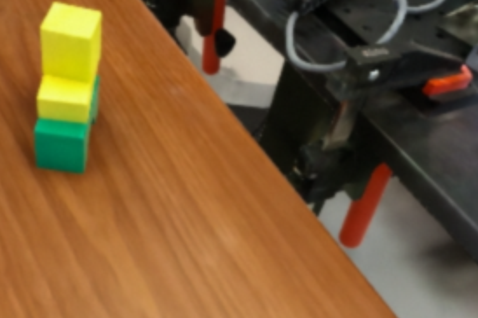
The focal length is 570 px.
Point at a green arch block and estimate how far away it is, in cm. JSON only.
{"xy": [58, 140], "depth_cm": 33.1}
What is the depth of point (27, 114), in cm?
38.0
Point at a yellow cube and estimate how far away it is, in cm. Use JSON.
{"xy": [75, 49], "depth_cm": 31.8}
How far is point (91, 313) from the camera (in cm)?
29.3
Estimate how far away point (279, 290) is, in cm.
31.4
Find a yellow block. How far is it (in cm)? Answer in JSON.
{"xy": [53, 100], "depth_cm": 32.3}
